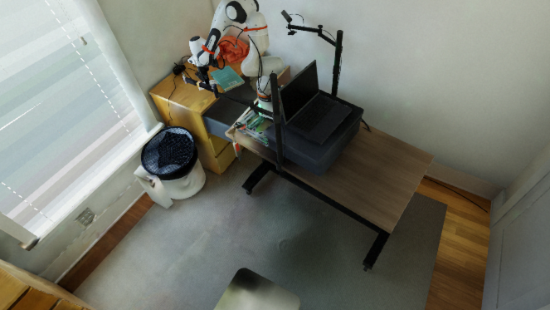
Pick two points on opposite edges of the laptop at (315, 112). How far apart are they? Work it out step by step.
True span ≈ 37.4 cm
Edges: (289, 80), (332, 132)
Span in the image = √((332 − 289)² + (132 − 80)²) = 67 px
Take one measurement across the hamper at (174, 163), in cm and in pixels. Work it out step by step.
True span ≈ 35.8 cm
Edges: (159, 178), (196, 145)
Span in the image = √((196 − 159)² + (178 − 145)²) = 50 px
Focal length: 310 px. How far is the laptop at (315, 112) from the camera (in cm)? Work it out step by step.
Depth = focal length × true span ÷ span in the image = 310 × 37.4 ÷ 67 = 173.0 cm
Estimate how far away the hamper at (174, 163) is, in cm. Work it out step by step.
Depth = focal length × true span ÷ span in the image = 310 × 35.8 ÷ 50 = 222.0 cm
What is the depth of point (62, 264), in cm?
212.2
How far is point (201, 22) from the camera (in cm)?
253.0
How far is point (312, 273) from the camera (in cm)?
219.7
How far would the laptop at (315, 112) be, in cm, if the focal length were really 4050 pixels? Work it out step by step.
Depth = focal length × true span ÷ span in the image = 4050 × 37.4 ÷ 67 = 2260.7 cm
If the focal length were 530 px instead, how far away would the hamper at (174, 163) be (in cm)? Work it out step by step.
Depth = focal length × true span ÷ span in the image = 530 × 35.8 ÷ 50 = 379.5 cm
